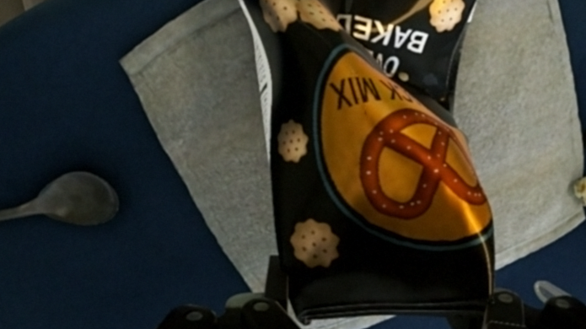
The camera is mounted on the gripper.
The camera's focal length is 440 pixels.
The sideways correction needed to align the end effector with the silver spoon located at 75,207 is 0.158 metres to the left.
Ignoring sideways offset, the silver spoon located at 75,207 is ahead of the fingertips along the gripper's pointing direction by 0.068 metres.
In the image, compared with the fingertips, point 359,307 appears lower.
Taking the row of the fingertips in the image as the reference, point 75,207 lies above it.
